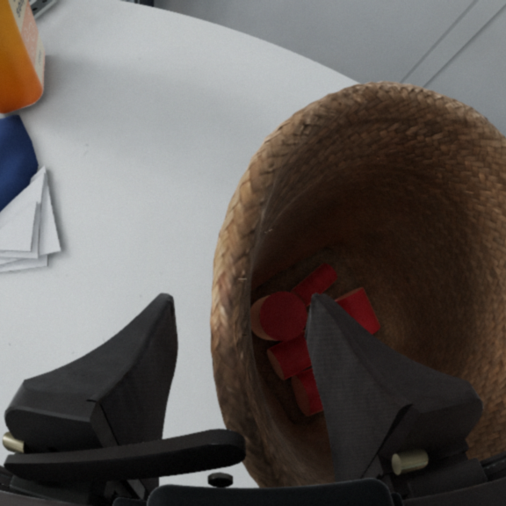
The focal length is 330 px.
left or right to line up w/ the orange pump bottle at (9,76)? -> left
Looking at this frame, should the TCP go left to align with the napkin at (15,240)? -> yes
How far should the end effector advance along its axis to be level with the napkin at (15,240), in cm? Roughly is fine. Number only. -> 18
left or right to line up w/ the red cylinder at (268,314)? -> right
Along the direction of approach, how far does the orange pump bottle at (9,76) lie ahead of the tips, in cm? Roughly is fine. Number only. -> 25
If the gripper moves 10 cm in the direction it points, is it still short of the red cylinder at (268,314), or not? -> yes
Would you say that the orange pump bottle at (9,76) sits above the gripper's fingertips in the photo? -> yes
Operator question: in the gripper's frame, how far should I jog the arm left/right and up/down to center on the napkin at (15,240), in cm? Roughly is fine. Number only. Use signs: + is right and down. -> -24, 4
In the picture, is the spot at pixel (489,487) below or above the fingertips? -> below
